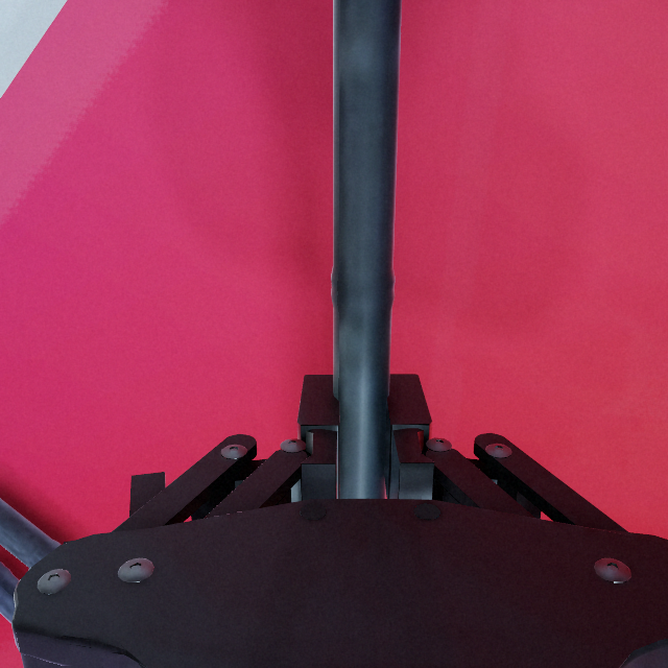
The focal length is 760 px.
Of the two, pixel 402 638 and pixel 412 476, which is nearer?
pixel 402 638

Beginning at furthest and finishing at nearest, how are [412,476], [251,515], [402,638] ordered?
[412,476] > [251,515] > [402,638]

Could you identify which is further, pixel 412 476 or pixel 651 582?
pixel 412 476

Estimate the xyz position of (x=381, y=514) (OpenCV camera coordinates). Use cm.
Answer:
(0.7, 2.5, 10.7)

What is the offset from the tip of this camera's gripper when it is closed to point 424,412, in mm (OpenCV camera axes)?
(11, -2, -19)

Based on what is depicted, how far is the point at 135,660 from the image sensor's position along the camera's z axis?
0.083 m

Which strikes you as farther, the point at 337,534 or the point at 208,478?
the point at 208,478

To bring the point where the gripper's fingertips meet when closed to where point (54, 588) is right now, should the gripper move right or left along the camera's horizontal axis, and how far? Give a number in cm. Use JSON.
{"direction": "left", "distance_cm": 4.0}

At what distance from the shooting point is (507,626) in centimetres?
8.7

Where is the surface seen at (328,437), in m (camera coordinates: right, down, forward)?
(-0.001, 0.018, 0.133)

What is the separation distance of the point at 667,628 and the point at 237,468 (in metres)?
0.069

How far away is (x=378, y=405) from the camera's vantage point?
14.4 centimetres

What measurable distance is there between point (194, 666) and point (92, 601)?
1.7 cm

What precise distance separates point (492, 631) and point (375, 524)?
23 mm

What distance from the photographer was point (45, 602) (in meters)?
0.091

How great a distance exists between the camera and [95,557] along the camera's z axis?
98 mm

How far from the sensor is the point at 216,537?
0.334 feet

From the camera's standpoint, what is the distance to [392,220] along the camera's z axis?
13.3 centimetres

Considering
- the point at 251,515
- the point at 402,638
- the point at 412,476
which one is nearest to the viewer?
the point at 402,638

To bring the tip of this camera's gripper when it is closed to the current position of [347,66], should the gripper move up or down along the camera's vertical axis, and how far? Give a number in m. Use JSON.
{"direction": "up", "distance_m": 0.059}

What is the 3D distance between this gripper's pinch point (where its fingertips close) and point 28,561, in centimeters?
14.4

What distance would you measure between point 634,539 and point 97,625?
0.069m

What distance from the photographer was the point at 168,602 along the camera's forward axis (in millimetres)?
90

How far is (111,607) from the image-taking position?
90mm

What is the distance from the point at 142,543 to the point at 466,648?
0.144 ft

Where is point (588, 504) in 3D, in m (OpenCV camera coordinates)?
(0.039, 0.026, 0.117)
